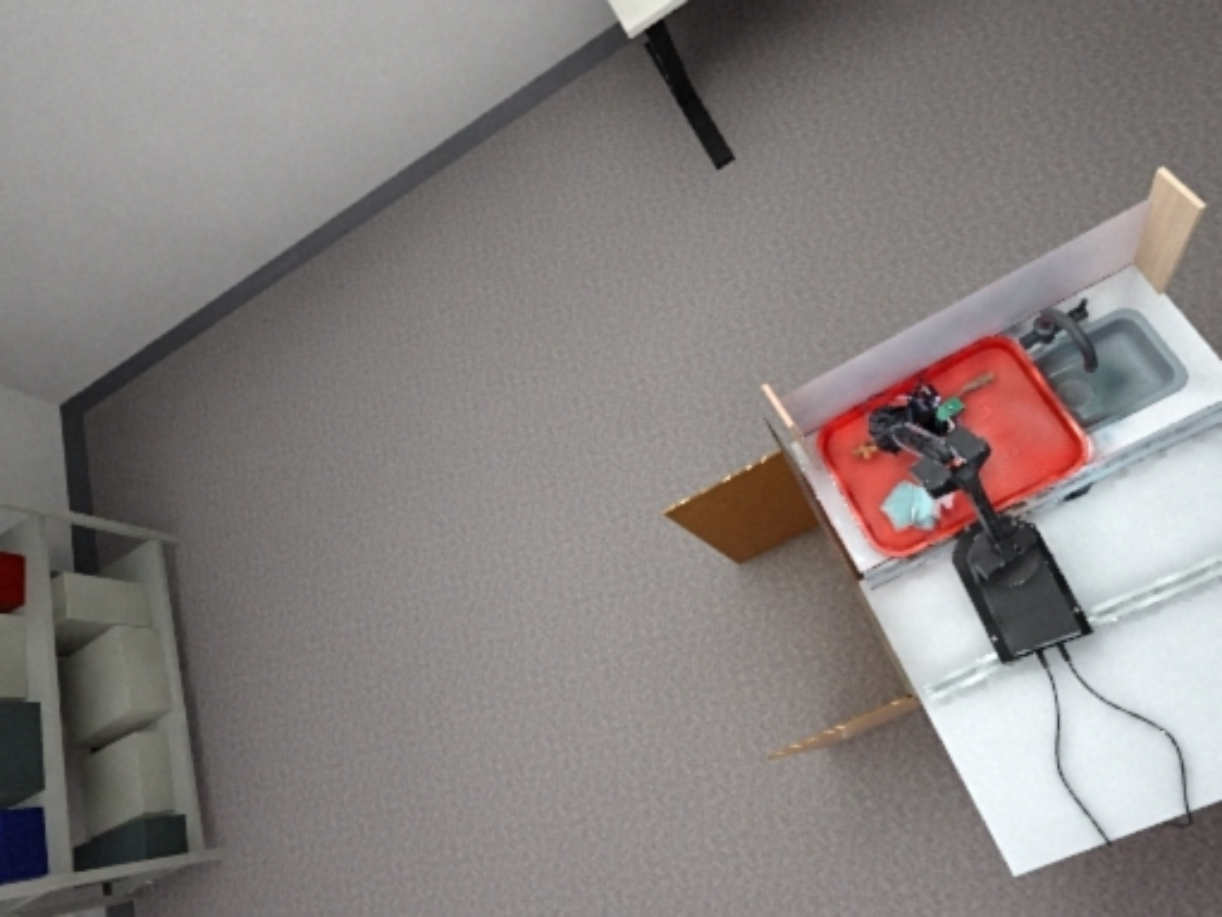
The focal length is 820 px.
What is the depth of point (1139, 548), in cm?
139.9
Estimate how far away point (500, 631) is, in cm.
263.7
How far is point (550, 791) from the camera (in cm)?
242.6
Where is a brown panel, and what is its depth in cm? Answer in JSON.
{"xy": [755, 528], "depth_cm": 214.4}
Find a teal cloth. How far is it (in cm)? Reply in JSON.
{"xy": [903, 514], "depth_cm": 152.3}
